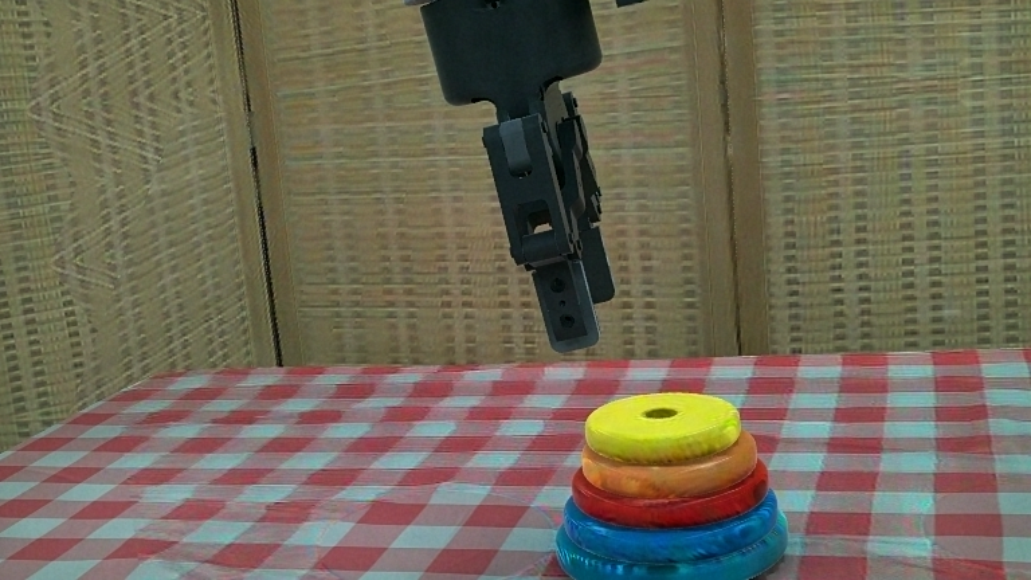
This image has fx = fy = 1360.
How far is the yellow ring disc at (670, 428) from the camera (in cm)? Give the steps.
Physical size ≈ 7.6 cm
Edges: (585, 428), (740, 428)
Size in pixels = 740 - 585 = 155 px
Distance from the camera = focal length · physical size / size in pixels = 1360 · 7.6 / 155 = 66.7 cm
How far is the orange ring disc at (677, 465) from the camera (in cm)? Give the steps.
Physical size ≈ 8.5 cm
Edges: (584, 475), (757, 458)
Size in pixels = √((757 - 584)² + (475 - 458)²) = 174 px
Distance from the camera = focal length · physical size / size in pixels = 1360 · 8.5 / 174 = 66.4 cm
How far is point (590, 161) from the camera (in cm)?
65.4
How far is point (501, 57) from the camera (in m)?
0.586
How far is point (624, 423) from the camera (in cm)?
67.5
